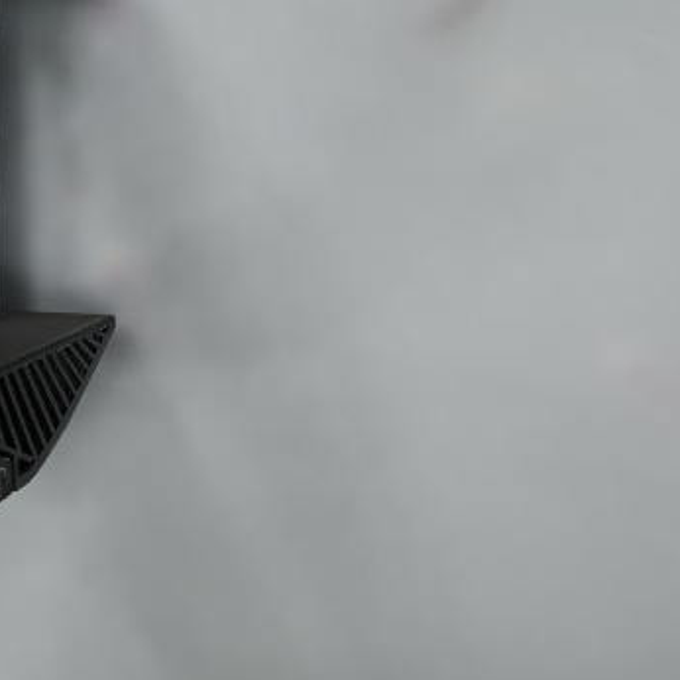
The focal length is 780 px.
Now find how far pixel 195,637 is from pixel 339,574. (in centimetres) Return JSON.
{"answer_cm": 4.1}
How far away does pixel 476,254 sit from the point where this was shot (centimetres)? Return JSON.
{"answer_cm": 17.4}
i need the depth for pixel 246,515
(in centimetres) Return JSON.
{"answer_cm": 19.9}
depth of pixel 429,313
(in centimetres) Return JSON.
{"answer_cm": 17.9}
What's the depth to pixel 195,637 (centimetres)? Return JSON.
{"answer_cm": 20.9}
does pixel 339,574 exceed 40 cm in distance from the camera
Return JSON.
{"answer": false}
